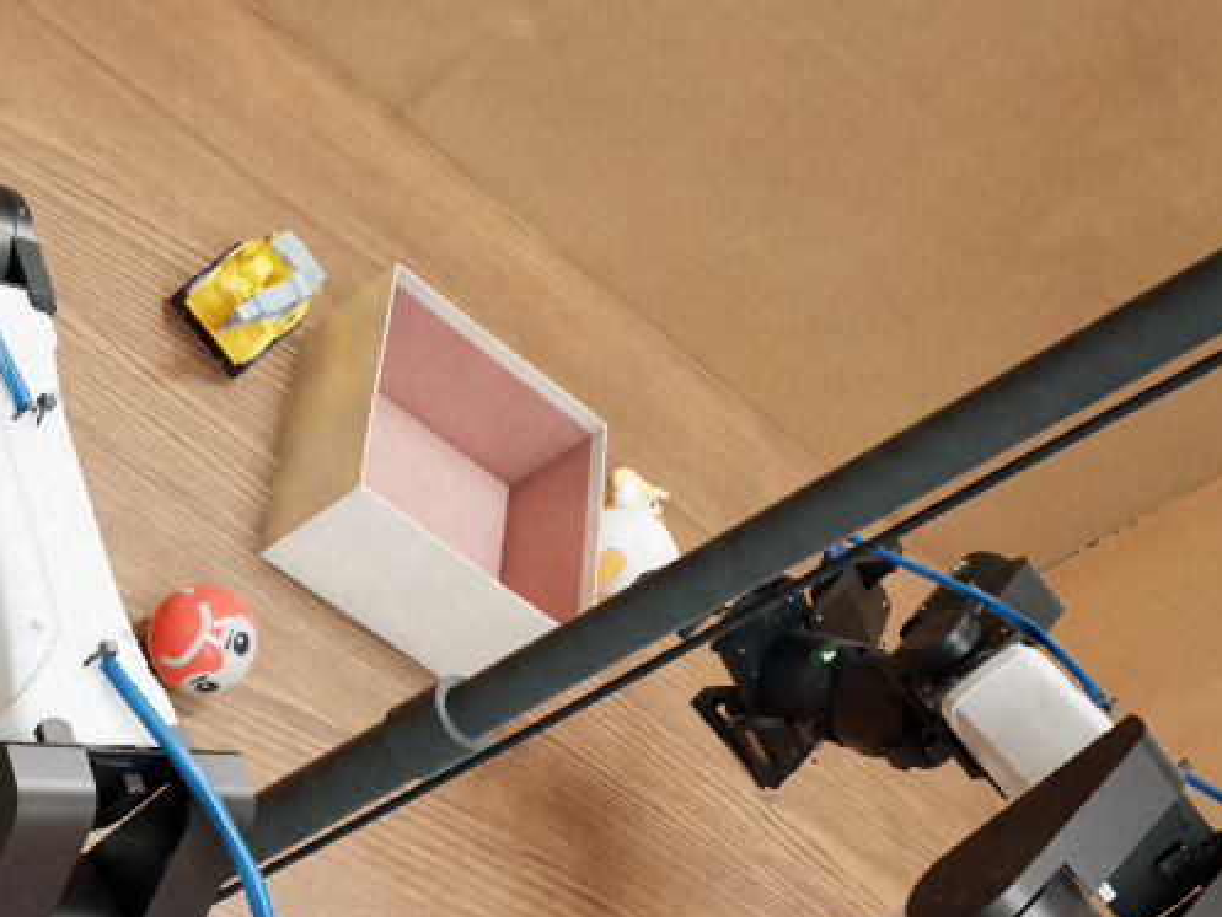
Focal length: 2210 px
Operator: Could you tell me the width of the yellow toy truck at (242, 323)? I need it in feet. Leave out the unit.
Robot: 0.3
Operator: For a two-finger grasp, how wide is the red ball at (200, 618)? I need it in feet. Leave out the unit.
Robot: 0.2
